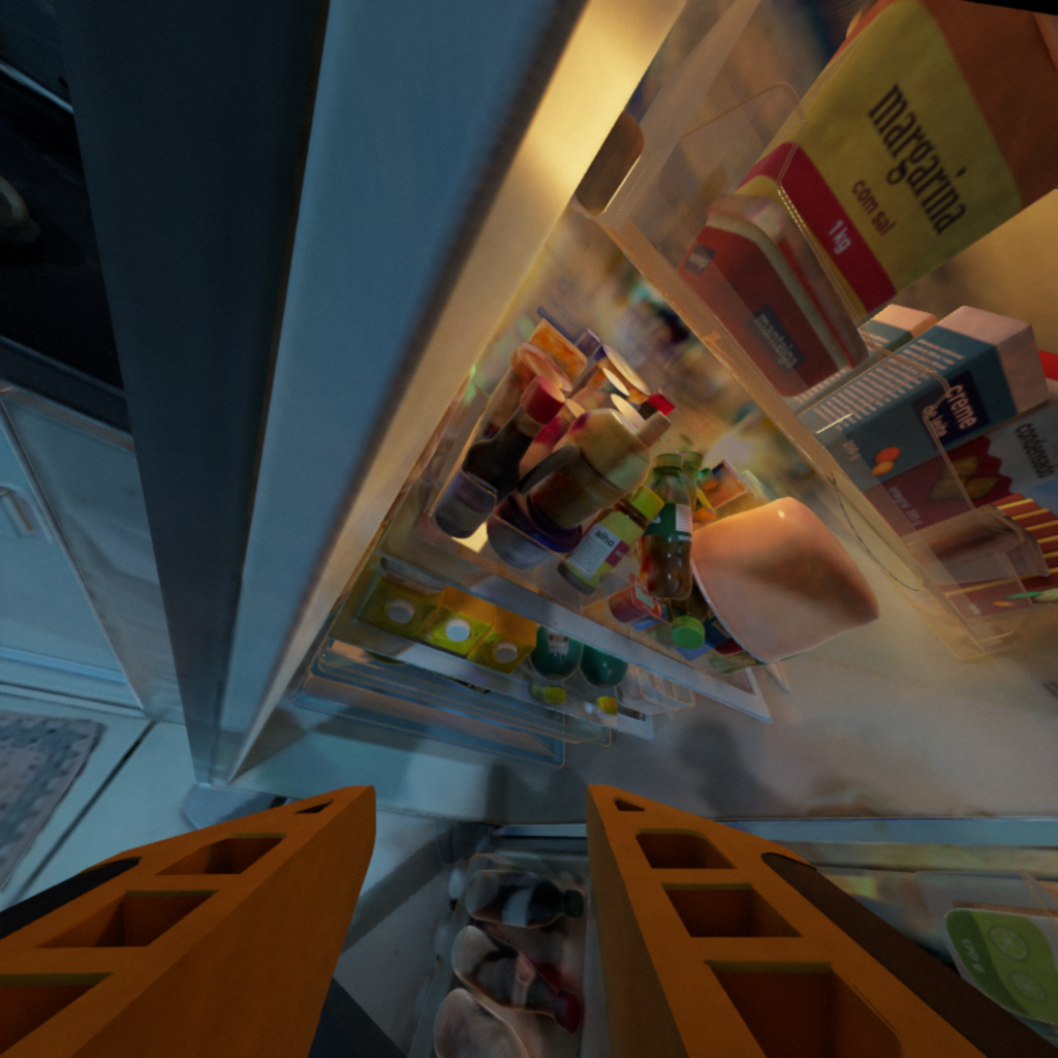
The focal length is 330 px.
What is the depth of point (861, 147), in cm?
13.9
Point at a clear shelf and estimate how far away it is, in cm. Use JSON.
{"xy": [902, 548], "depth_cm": 24.2}
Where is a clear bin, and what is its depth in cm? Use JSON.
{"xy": [566, 582], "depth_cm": 31.2}
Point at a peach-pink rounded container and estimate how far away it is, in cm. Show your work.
Location: (789, 580)
Edges: (755, 508), (813, 647)
Apparent size = sqrt((813 - 755)^2 + (647 - 508)^2) = 151 px
Real size: about 14.0 cm
Depth = focal length * real size / apparent size = 330 * 14.0 / 151 = 30.6 cm
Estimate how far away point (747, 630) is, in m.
0.31
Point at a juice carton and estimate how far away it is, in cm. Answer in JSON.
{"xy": [501, 653], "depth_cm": 44.3}
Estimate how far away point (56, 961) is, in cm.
3.0
